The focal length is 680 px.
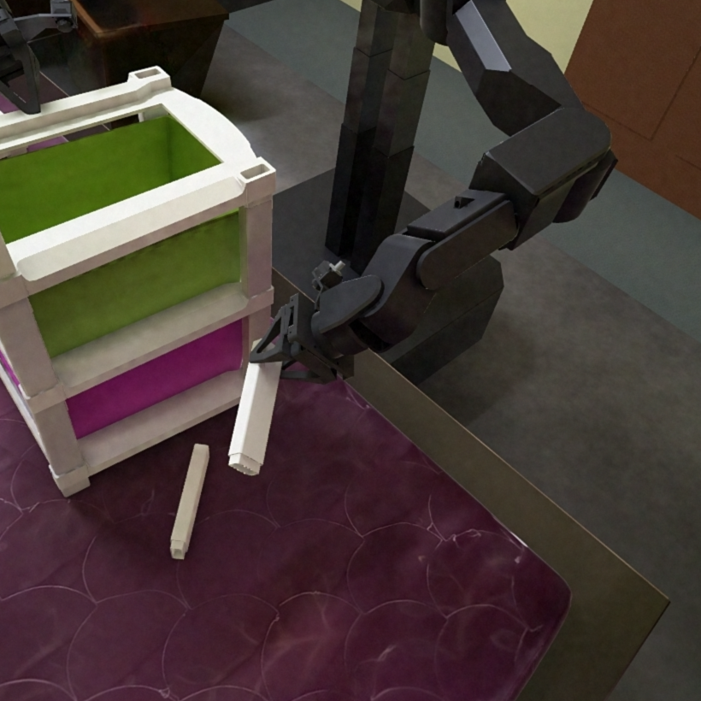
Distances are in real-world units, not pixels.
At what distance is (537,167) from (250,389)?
0.408m

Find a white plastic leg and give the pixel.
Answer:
(263, 404)

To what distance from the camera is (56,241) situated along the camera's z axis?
704 millimetres

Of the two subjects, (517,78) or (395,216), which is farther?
(395,216)

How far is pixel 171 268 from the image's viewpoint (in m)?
0.844

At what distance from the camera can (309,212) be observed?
1813mm

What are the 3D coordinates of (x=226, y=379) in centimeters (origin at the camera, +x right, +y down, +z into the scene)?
(-19.1, 4.6, 105.5)

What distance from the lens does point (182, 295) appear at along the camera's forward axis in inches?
35.40

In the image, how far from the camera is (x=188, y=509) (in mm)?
932

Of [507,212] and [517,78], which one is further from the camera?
[517,78]

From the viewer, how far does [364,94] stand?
1384 millimetres

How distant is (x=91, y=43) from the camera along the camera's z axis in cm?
209.7

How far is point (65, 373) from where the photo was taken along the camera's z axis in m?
0.821

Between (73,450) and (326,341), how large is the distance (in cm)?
39.5

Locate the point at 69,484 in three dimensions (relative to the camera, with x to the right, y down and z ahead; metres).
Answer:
(-0.384, 0.183, 0.930)

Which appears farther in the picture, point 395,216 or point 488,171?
point 395,216

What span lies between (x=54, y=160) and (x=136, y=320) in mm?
237

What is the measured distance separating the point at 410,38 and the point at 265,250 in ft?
1.953
